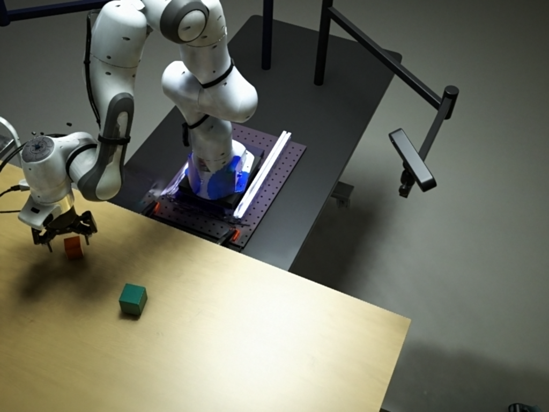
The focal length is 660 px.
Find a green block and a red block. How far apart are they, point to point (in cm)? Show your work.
Green block: pixel (138, 296), depth ≈ 154.4 cm
Red block: pixel (74, 249), depth ≈ 164.4 cm
Gap across the image ≈ 20.7 cm
Depth gap = 164.4 - 154.4 = 10.0 cm
Total distance = sqrt(gap across the image^2 + depth gap^2) = sqrt(20.7^2 + 10.0^2) = 23.0 cm
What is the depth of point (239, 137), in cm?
208.9
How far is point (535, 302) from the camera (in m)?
2.71
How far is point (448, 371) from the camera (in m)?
2.50
